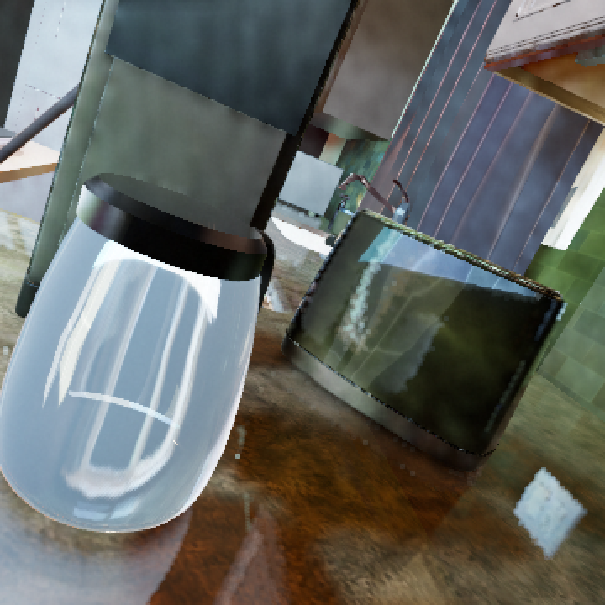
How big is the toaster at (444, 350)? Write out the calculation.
Real size ≈ 23.0 cm
Opposite edges: (309, 286), (525, 389)
Size in the image = √((525 − 309)² + (389 − 286)²) = 239 px
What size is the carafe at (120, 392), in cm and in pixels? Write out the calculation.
Real size ≈ 17.0 cm
Opposite edges: (76, 527), (186, 196)
Size in the image = √((186 − 76)² + (527 − 196)²) = 349 px
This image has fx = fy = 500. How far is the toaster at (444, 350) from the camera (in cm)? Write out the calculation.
Distance = focal length × real size ÷ size in the image = 500 × 23.0 ÷ 239 = 48.1 cm
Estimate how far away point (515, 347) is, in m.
0.445
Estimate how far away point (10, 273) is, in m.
0.503
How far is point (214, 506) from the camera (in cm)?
30.0
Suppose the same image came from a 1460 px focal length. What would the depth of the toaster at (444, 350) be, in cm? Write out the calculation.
Distance = focal length × real size ÷ size in the image = 1460 × 23.0 ÷ 239 = 140.5 cm
